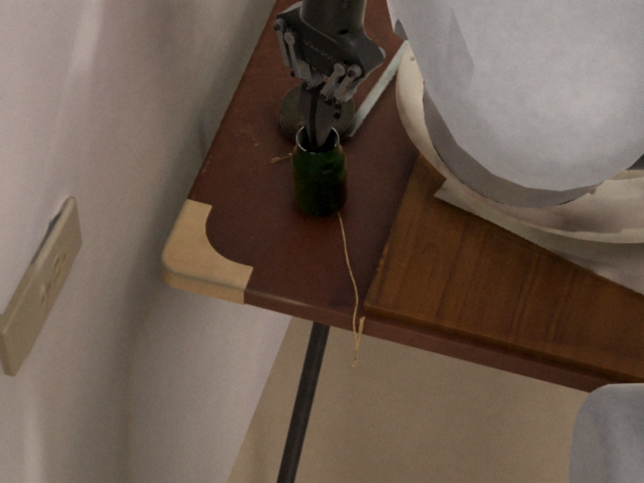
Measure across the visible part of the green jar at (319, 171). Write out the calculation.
True span ~ 4.6 cm
Edge pixels: (292, 173), (346, 170)
Span in the image = sqrt((346 - 292)**2 + (173 - 170)**2) = 54 px
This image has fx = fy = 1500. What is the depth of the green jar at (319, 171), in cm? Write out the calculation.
Distance from the camera = focal length * true span / span in the image = 1500 * 4.6 / 54 = 127.8 cm
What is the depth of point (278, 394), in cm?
207.3
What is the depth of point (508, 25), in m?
0.600
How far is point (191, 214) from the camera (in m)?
1.319
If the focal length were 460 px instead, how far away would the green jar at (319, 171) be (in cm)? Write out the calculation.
Distance from the camera = focal length * true span / span in the image = 460 * 4.6 / 54 = 39.2 cm
